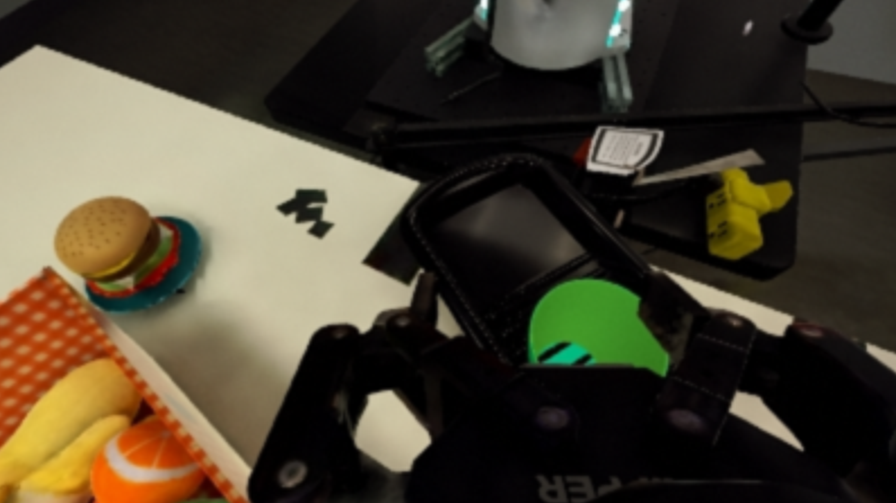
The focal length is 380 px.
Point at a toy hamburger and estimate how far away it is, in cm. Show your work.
Position in the image: (104, 219)
Edge pixels: (75, 207), (126, 257)
Size in the image = sqrt((126 - 75)^2 + (257 - 207)^2) = 71 px
Physical size: about 5.5 cm
Distance = focal length * physical size / size in the image = 380 * 5.5 / 71 = 29.4 cm
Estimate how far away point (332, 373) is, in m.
0.10
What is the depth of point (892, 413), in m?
0.08
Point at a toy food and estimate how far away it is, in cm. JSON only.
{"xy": [145, 244], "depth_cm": 31.1}
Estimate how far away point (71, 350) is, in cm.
26.2
